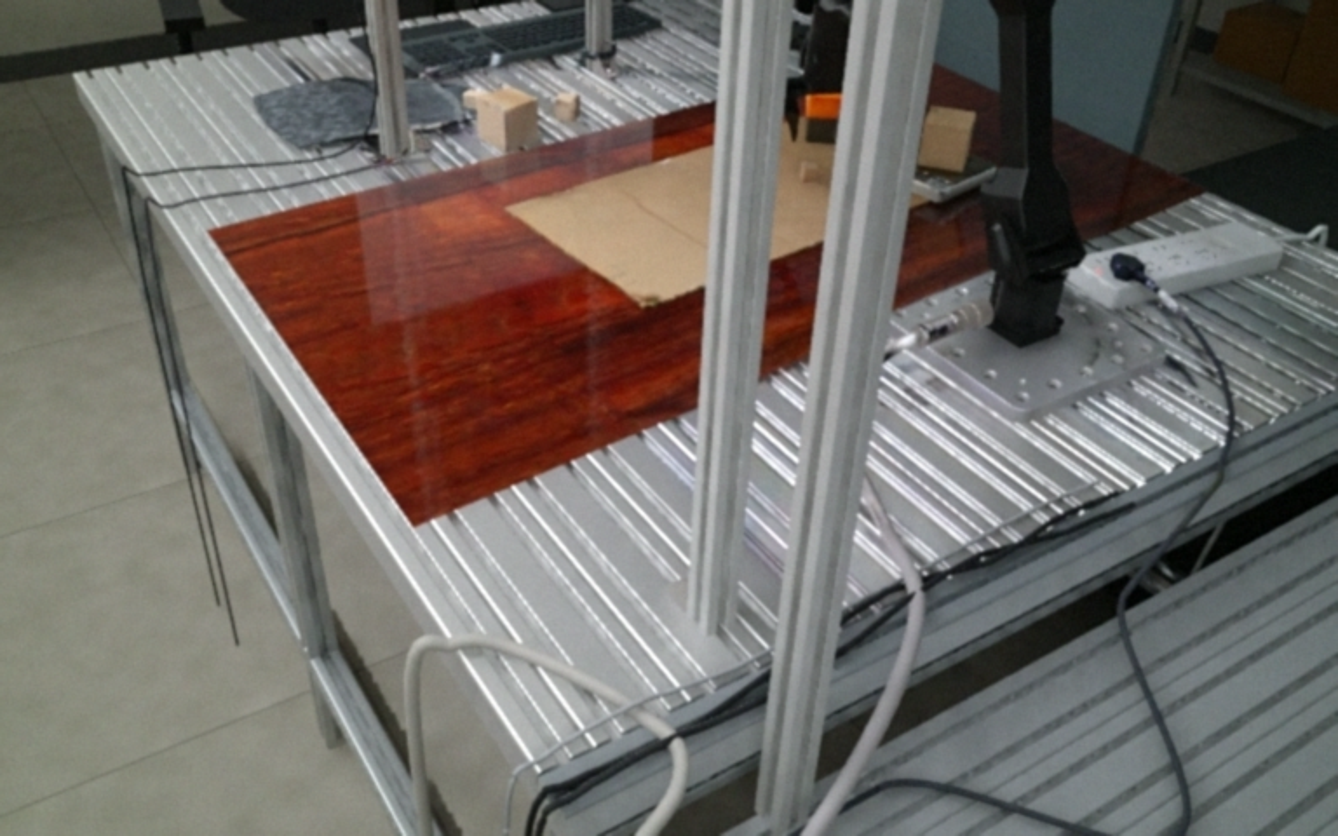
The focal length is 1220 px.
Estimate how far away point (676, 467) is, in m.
1.123
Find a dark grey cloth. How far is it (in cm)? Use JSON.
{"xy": [333, 105], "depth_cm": 172.0}
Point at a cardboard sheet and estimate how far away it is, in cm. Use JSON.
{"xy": [668, 262], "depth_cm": 141.6}
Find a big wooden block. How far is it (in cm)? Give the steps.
Pixel: (514, 128)
Edges: (477, 119), (538, 119)
Size in pixels = 538 - 477 = 61 px
Physical size ~ 8.3 cm
Distance = focal length * physical size / size in pixels = 1220 * 8.3 / 61 = 166.0 cm
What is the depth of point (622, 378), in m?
1.228
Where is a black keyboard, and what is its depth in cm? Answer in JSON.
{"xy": [427, 51], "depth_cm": 190.2}
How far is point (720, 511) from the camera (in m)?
0.874
